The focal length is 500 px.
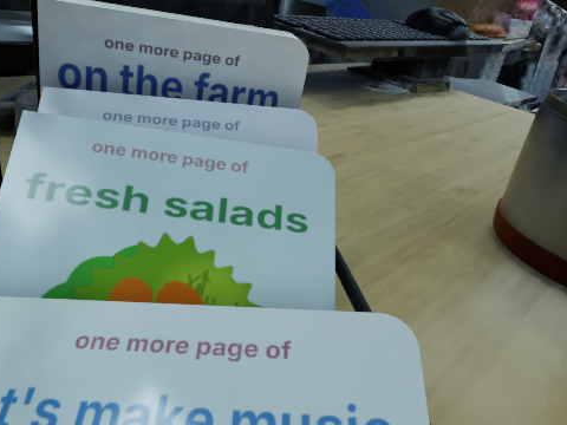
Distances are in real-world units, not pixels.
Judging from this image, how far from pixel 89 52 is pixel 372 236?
17.5 cm

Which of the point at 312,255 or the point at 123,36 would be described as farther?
the point at 123,36

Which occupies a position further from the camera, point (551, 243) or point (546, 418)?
point (551, 243)

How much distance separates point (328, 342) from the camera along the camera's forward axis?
9.5 cm

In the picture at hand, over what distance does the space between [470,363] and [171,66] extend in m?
0.158

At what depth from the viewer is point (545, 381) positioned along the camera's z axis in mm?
197

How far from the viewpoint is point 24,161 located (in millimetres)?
127

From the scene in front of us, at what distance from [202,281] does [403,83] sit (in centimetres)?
60.7

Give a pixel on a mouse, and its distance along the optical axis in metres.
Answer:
(457, 28), 0.673 metres

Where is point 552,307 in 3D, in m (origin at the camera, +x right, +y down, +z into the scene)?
(0.130, 0.046, 0.247)

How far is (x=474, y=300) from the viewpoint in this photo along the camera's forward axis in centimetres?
23.9

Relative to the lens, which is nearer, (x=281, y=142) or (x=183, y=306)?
(x=183, y=306)

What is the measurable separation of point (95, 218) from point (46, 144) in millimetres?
25

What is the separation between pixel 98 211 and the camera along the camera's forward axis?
0.126 metres

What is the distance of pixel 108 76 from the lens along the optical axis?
0.164 meters

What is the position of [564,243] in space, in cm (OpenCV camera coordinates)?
(14.3, 1.6, 26.0)

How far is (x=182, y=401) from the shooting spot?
88 millimetres

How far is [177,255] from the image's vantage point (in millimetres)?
126
